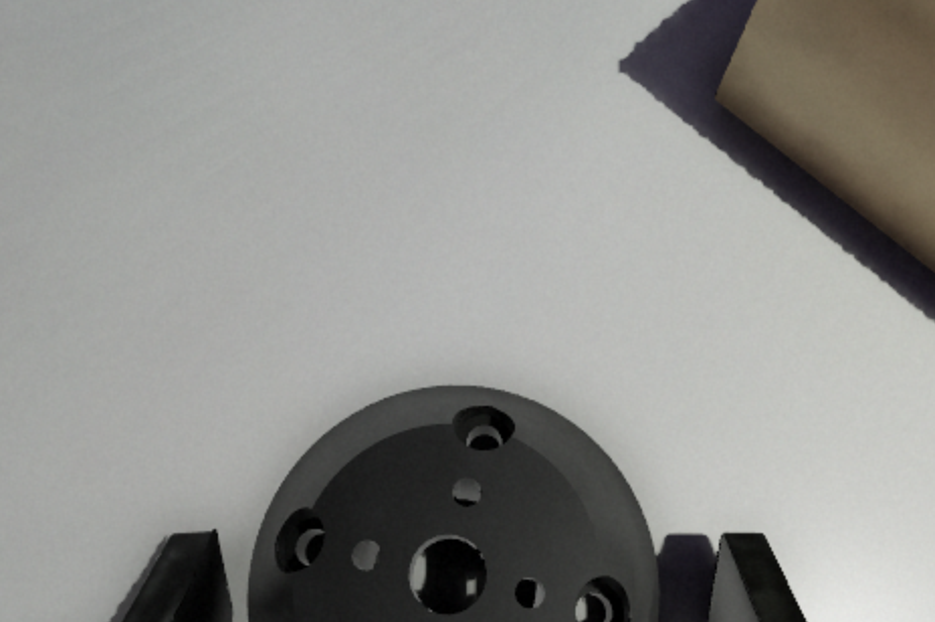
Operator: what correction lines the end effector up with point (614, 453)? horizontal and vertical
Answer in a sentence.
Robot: Move the gripper 27 mm right and 11 mm up.
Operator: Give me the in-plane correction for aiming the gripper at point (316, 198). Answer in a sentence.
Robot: You'd go 34 mm left and 50 mm up.
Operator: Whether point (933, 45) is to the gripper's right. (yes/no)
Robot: yes
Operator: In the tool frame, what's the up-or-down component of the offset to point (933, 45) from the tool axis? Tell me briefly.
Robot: Estimate: 82 mm up.
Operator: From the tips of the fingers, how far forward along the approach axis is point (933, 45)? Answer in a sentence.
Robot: I'd say 19 mm.
